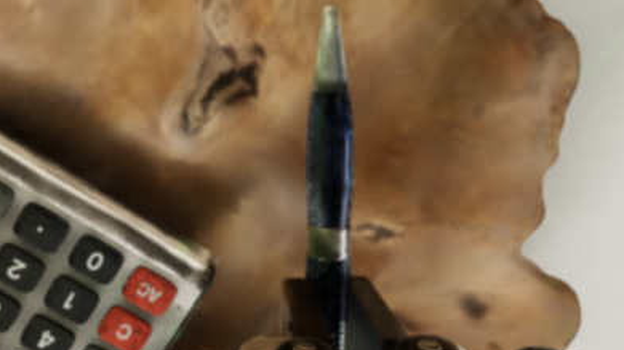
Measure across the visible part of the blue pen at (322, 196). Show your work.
Actual size ≈ 1.1 cm
Opposite edges: (305, 196), (353, 196)
Apparent size = 353 − 305 = 48 px
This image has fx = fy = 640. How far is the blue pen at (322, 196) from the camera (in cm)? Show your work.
Distance from the camera = focal length × actual size ÷ apparent size = 640 × 1.1 ÷ 48 = 14.7 cm
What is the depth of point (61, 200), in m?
0.18
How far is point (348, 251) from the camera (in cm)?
15.4
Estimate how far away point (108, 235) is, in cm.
18.2
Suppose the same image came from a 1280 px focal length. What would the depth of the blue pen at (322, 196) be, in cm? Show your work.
Distance from the camera = focal length × actual size ÷ apparent size = 1280 × 1.1 ÷ 48 = 29.3 cm
